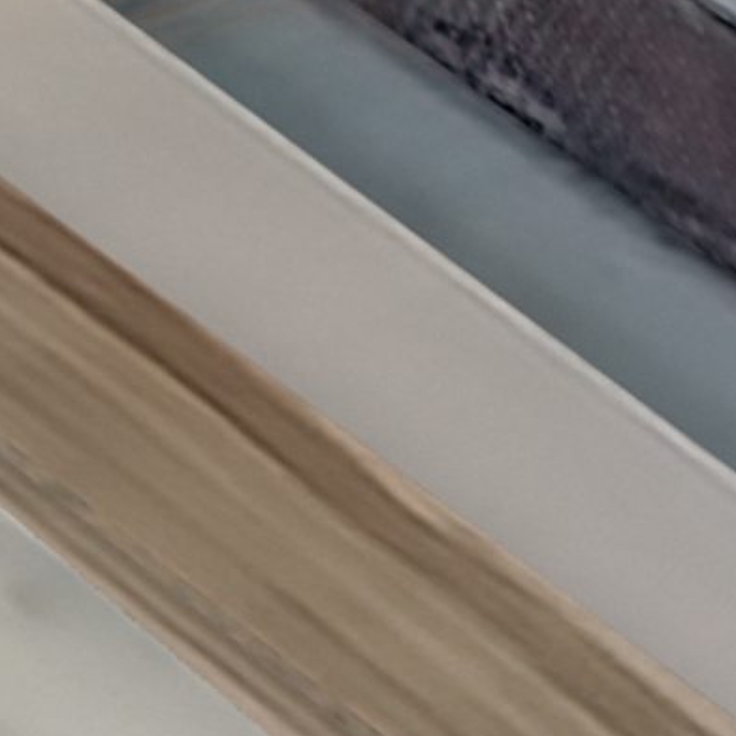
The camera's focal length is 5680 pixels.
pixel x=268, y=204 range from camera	63.7 cm
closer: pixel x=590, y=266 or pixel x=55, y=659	Pixel x=55, y=659
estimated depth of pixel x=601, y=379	61.4 cm
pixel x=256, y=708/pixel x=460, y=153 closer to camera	Pixel x=256, y=708
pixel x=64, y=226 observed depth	59.8 cm
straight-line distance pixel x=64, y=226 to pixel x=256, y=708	7.8 cm
